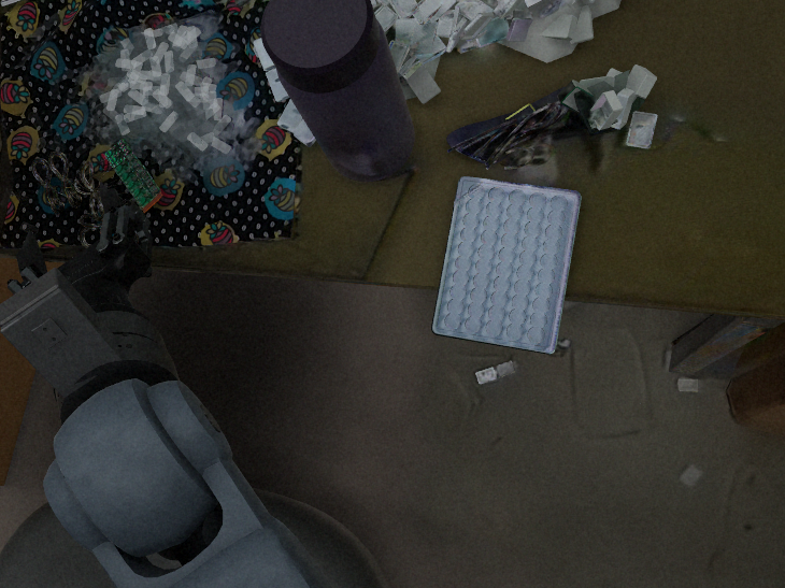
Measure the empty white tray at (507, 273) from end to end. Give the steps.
Real size ≈ 12.9 cm
Endpoints: (492, 344), (520, 183)
Size in the image = √((520 - 492)² + (344 - 183)²) = 163 px
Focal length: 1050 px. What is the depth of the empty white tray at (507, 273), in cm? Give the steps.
Distance from the camera = focal length × real size / size in the image = 1050 × 12.9 / 163 = 83.1 cm
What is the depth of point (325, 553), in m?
1.285
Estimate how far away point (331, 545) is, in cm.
129.6
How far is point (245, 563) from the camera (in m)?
0.544
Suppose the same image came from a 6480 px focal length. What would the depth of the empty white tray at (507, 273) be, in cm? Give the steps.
Distance from the camera = focal length × real size / size in the image = 6480 × 12.9 / 163 = 512.8 cm
